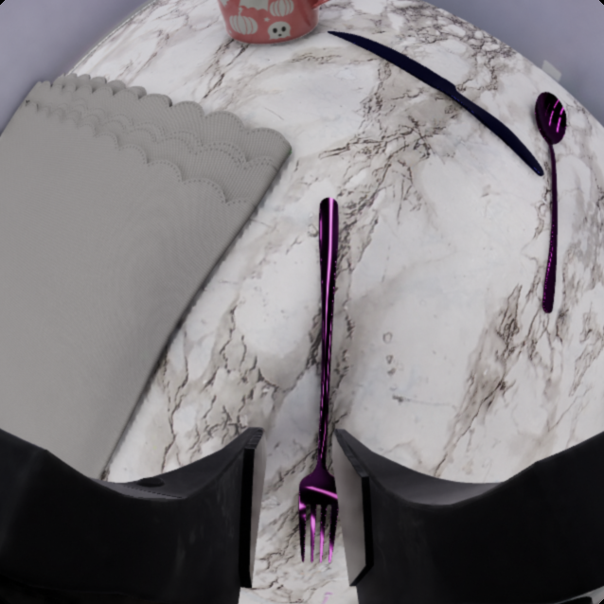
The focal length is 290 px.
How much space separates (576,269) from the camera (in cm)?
15.5

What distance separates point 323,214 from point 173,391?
0.440 ft

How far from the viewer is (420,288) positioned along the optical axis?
0.157m

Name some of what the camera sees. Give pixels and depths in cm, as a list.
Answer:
- purple fork (319, 477): 14.4 cm
- purple utensil (549, 103): 15.5 cm
- knife (490, 123): 16.4 cm

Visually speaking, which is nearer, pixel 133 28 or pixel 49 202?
pixel 49 202

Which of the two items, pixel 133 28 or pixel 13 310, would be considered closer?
pixel 13 310

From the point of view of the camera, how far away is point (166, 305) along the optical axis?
152mm

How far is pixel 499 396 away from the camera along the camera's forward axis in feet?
0.488

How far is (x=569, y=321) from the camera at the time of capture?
15.1 cm

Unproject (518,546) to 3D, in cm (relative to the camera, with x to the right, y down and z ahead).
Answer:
(1.8, 2.0, 1.3)

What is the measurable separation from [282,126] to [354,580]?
0.234 m

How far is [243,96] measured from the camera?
0.174 meters

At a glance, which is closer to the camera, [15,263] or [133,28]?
[15,263]

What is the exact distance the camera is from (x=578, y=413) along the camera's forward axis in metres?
0.144

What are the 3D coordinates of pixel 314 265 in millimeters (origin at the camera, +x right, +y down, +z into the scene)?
(7, -20, 160)

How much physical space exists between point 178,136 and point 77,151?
0.350 ft

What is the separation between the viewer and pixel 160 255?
0.158 meters

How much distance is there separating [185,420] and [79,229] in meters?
0.152
